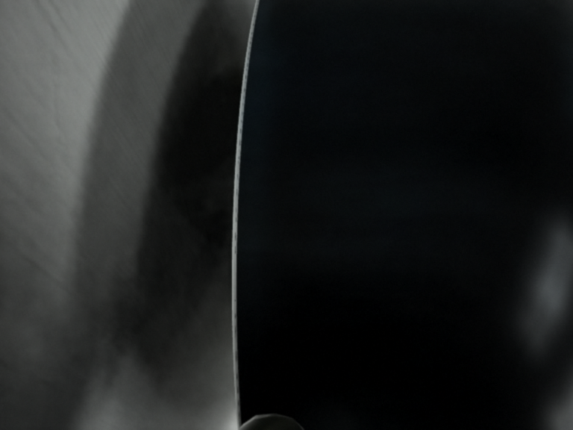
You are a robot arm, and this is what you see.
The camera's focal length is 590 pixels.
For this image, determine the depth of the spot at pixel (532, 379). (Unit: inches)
5.3

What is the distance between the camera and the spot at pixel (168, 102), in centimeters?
20.3

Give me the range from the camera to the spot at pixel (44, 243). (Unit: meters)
0.149

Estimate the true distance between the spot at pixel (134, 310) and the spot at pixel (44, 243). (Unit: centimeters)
5.7

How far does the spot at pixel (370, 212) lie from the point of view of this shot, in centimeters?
13.7

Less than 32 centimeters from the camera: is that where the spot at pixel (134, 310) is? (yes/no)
yes

